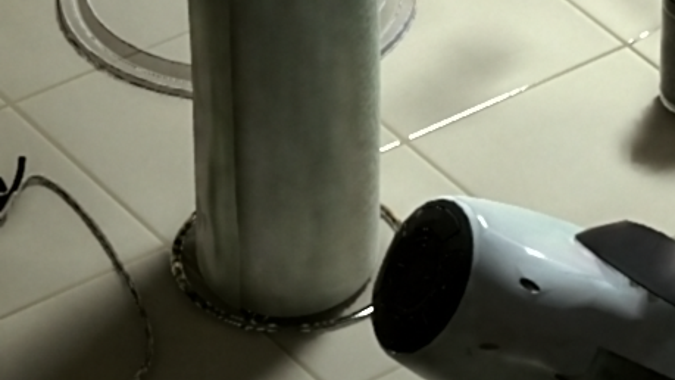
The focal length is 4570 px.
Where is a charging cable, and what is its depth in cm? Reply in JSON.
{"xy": [6, 199], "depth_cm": 241.0}
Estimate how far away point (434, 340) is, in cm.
189.8
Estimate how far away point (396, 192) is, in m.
2.44
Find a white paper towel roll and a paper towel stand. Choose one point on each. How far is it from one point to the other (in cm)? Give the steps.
White paper towel roll: pixel (313, 214), depth ≈ 231.0 cm
Paper towel stand: pixel (175, 261), depth ≈ 237.9 cm
Difference across the image ≈ 8.3 cm
Depth difference = 237.9 − 231.0 = 6.9 cm
Straight-line distance = √(difference across the image² + depth difference²) = √(8.3² + 6.9²) = 10.8 cm
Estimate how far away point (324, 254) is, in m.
2.33
